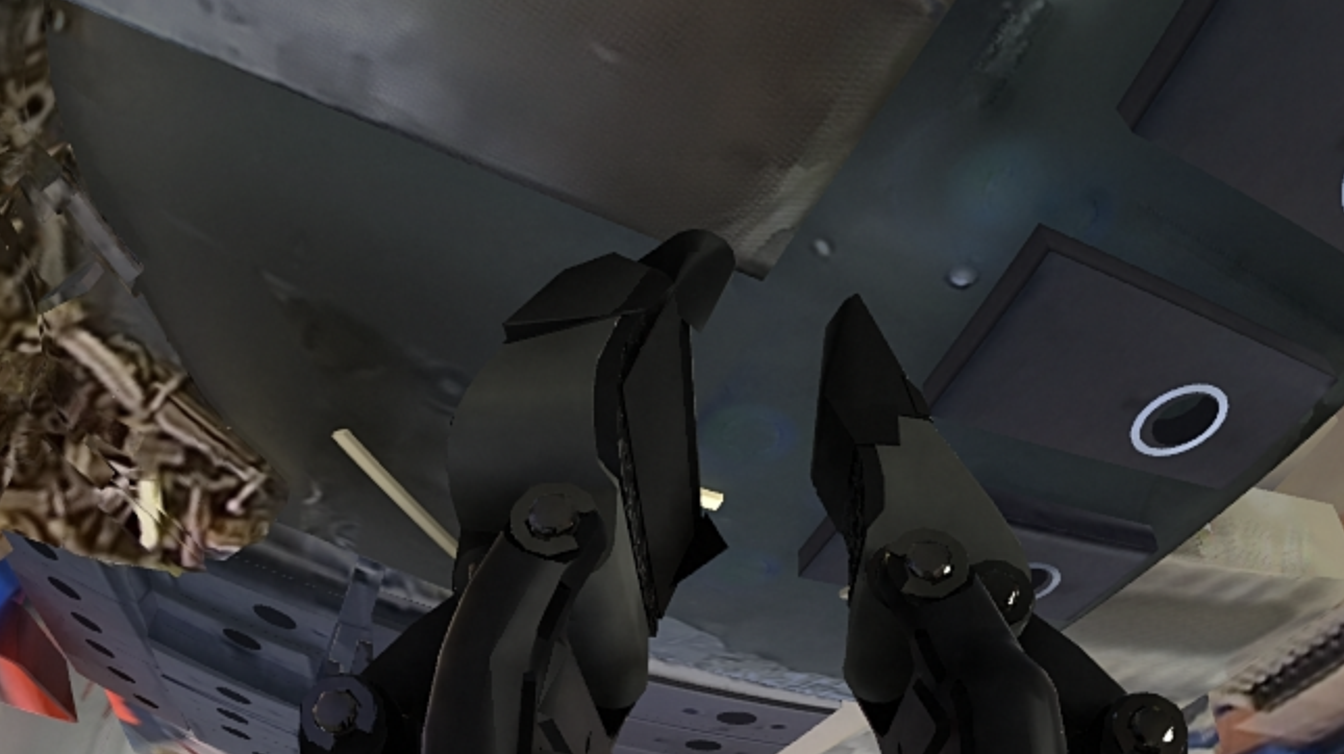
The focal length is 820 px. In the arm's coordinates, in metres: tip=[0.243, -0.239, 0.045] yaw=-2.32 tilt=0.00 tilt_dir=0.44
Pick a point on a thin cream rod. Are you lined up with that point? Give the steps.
Thin cream rod: at (436, 532)
Where the gripper would land: (772, 217)
Offset right in the picture ≈ -0.102 m
Offset up in the picture ≈ -0.121 m
Picture right, in the arm's axes = (cos(yaw), sin(yaw)) = (cos(-2.32), sin(-2.32)) = (-0.681, -0.732)
Picture up, in the arm's axes = (-sin(yaw), cos(yaw)) = (0.732, -0.681)
Move = offset right * picture right + offset up * picture up = -0.102 * (-0.681, -0.732) + (-0.121) * (0.732, -0.681) = (-0.019, 0.157) m
Goal = tip + move = (0.243, -0.239) + (-0.019, 0.157) = (0.224, -0.082) m
Distance to move = sqrt((-0.019)^2 + 0.157^2) = 0.158 m
Lined up (within 0.02 m)? 0.158 >= 0.02, so no
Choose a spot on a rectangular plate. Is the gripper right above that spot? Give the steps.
Rectangular plate: at (1090, 342)
Where the gripper would land: (772, 217)
Offset right in the picture ≈ 0.069 m
Offset up in the picture ≈ -0.024 m
Picture right, in the arm's axes = (cos(yaw), sin(yaw)) = (cos(-2.32), sin(-2.32)) = (-0.681, -0.732)
Picture up, in the arm's axes = (-sin(yaw), cos(yaw)) = (0.732, -0.681)
Move = offset right * picture right + offset up * picture up = 0.069 * (-0.681, -0.732) + (-0.024) * (0.732, -0.681) = (-0.065, -0.034) m
Goal = tip + move = (0.243, -0.239) + (-0.065, -0.034) = (0.178, -0.273) m
Distance to move = sqrt((-0.065)^2 + (-0.034)^2) = 0.073 m
Lined up (within 0.02 m)? 0.073 >= 0.02, so no
